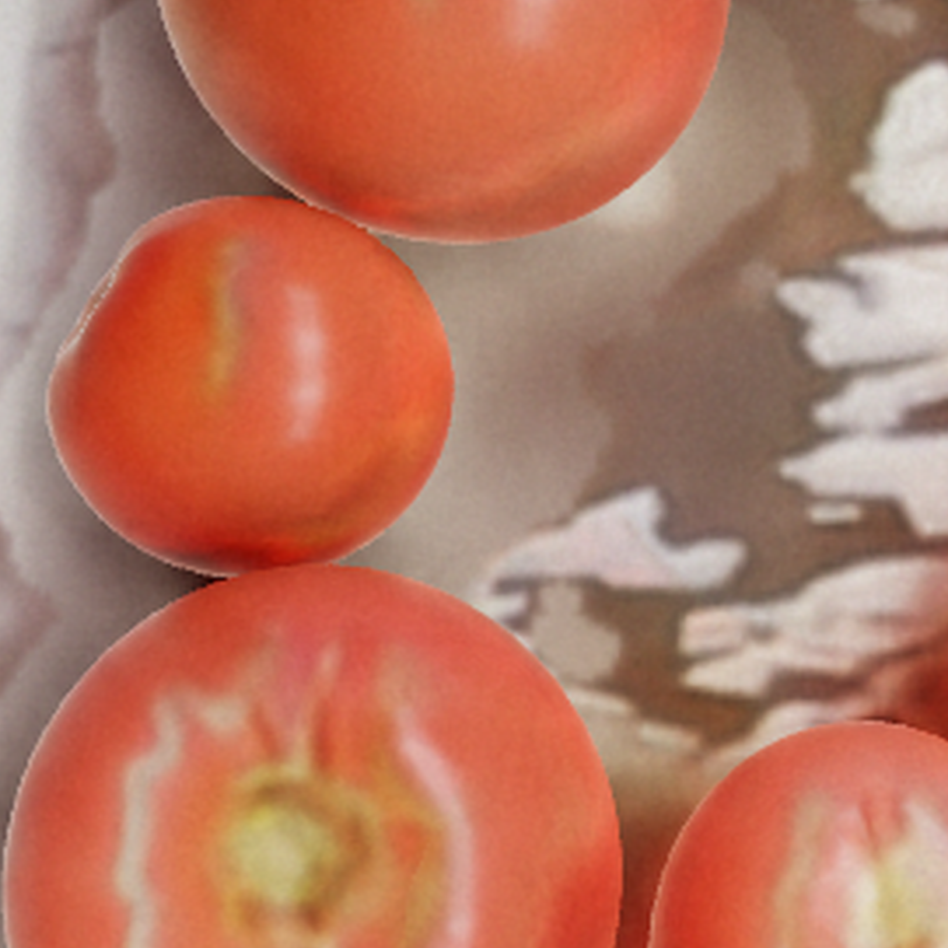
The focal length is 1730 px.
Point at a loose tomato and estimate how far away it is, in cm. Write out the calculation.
Location: (306, 750)
Opposite edges: (3, 883), (622, 883)
Apparent span = 622 - 3 = 619 px
True span ≈ 8.2 cm
Distance from the camera = focal length * true span / apparent span = 1730 * 8.2 / 619 = 22.9 cm
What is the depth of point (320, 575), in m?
0.24
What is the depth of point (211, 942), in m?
0.21
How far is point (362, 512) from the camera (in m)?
0.26
